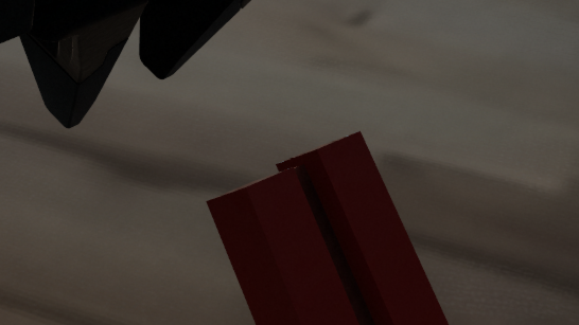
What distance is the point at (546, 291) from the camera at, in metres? 0.394 m
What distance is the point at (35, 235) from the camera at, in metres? 0.419 m
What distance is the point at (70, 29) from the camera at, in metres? 0.287 m
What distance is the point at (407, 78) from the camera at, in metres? 0.504 m
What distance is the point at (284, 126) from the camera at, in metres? 0.475 m
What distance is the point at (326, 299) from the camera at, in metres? 0.315 m
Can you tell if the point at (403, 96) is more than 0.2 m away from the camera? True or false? true
